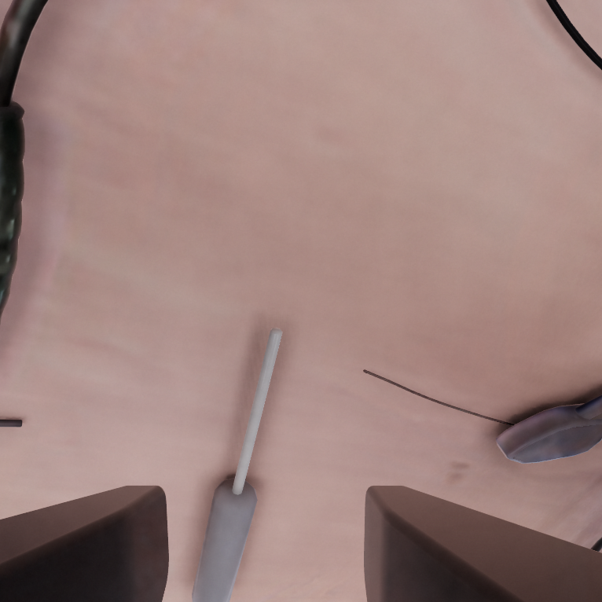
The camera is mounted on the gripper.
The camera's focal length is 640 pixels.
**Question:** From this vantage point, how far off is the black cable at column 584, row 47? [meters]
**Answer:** 0.17

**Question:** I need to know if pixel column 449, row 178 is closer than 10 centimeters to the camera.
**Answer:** no

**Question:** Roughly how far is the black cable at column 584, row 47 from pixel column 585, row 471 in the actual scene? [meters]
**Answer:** 0.20

